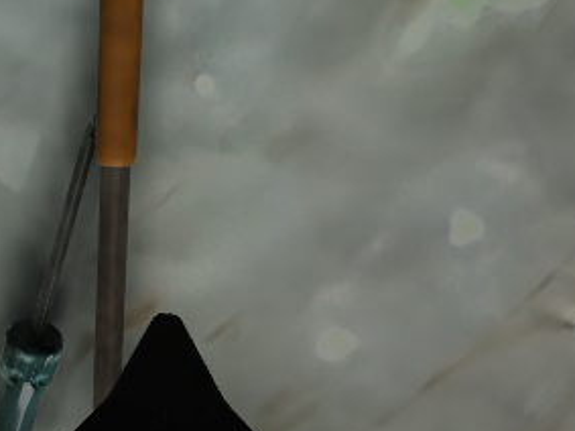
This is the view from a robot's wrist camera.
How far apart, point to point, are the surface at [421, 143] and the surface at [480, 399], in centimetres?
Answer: about 8.3 centimetres
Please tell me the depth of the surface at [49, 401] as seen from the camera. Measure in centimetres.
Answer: about 18.3 centimetres
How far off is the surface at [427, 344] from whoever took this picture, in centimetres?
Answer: about 19.7 centimetres
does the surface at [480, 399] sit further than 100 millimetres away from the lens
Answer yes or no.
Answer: yes
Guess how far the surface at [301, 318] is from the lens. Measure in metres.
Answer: about 0.188 metres
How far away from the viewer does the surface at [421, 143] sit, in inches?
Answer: about 7.0 inches
